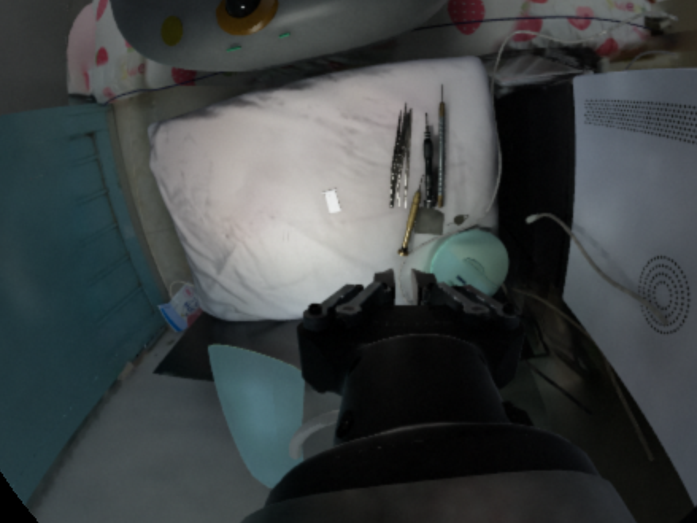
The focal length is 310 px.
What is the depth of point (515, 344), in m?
0.106
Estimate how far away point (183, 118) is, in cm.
39.7
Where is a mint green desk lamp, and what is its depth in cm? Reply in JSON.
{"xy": [267, 412], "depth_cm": 19.7}
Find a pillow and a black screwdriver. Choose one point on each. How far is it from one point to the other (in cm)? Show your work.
Pillow: pixel (80, 42), depth ≈ 48.3 cm
Black screwdriver: pixel (429, 175), depth ≈ 39.4 cm
Gap across the image ≈ 104.3 cm
Depth gap = 48.3 − 39.4 = 8.9 cm
Straight-line distance = √(gap across the image² + depth gap²) = √(104.3² + 8.9²) = 104.7 cm
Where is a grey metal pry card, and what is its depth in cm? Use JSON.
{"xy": [434, 228], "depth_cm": 43.2}
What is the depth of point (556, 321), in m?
0.453
